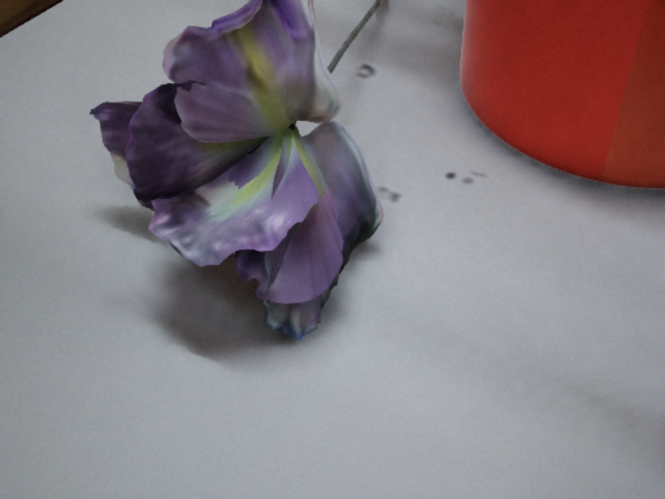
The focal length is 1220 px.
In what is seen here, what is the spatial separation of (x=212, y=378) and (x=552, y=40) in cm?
19.6

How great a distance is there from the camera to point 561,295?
46.4 centimetres

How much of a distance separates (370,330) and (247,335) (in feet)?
0.146

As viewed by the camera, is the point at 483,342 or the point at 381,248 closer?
the point at 483,342

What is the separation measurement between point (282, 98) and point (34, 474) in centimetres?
15.2

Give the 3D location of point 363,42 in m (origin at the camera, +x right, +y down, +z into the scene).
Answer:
(0.015, -0.103, 0.605)

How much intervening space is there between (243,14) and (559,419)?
170 millimetres

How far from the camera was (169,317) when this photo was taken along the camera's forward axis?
438 mm

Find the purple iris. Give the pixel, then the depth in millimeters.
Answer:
(235,72), 403 millimeters

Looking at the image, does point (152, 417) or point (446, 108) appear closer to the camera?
point (152, 417)

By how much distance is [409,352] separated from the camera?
433 mm

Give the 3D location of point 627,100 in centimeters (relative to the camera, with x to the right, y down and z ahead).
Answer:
(11.9, -6.0, 49.0)

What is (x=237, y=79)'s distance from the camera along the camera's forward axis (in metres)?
0.404

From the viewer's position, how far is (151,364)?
0.419 m

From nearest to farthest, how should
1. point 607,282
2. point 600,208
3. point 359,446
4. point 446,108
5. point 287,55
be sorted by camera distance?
point 359,446
point 287,55
point 607,282
point 600,208
point 446,108

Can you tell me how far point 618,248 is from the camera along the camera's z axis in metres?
0.490

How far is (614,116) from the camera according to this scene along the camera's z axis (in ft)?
1.630

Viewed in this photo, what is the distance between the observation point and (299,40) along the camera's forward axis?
0.429 meters
